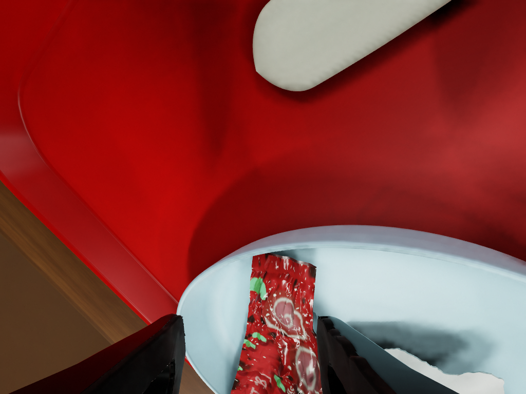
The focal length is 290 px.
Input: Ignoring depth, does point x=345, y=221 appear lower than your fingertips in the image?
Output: no
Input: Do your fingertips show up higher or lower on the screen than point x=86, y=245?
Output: lower
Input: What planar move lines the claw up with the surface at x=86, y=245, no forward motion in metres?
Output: left: 0.088 / up: 0.001
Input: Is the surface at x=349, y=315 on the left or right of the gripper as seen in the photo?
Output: right
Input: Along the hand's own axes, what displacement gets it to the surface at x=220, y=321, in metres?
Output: left: 0.020 / down: 0.045 / forward: 0.068
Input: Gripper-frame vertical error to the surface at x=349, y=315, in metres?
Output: down: 0.018
